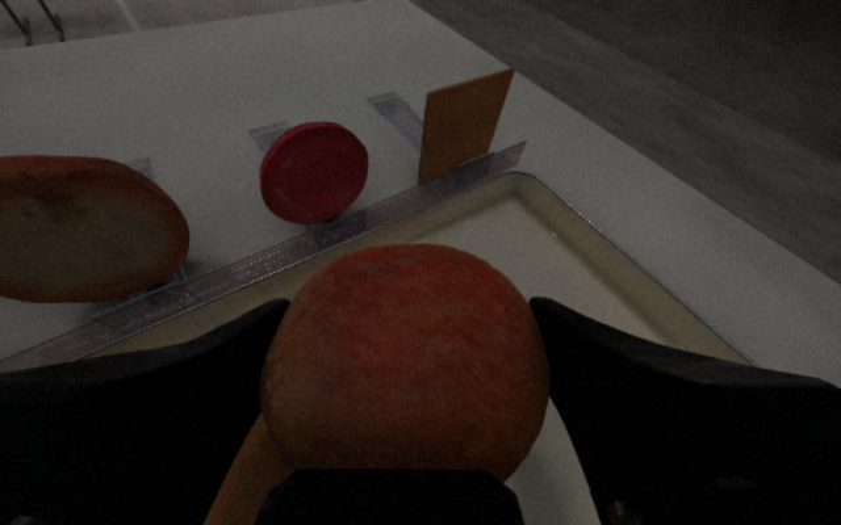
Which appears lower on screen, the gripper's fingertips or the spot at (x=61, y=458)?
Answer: the spot at (x=61, y=458)
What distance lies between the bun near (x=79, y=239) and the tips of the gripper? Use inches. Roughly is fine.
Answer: 7
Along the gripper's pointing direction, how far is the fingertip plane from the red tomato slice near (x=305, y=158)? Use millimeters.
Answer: 100
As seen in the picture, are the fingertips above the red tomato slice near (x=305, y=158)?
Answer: no
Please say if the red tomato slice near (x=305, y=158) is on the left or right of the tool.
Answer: left
